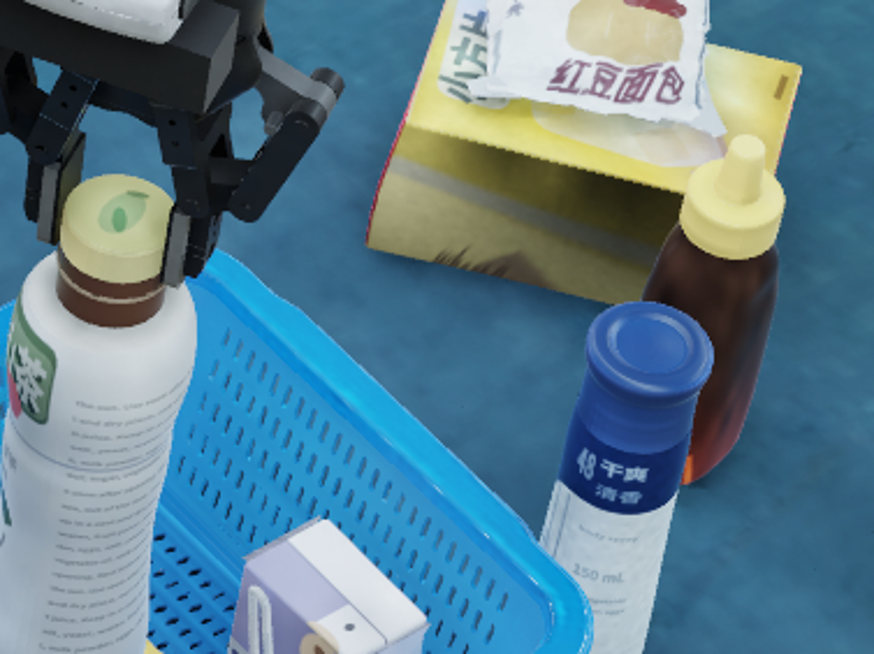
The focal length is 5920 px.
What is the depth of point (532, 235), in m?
2.503
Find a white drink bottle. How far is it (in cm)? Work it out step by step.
Location: (89, 478)
Edges: (0, 464), (159, 491)
Size in pixels = sqrt((159 - 0)^2 + (491 - 464)^2) = 161 px
Real size: about 5.7 cm
Distance = focal length * real size / size in pixels = 5920 * 5.7 / 161 = 209.6 cm
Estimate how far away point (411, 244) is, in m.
2.520
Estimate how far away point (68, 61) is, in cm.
187.6
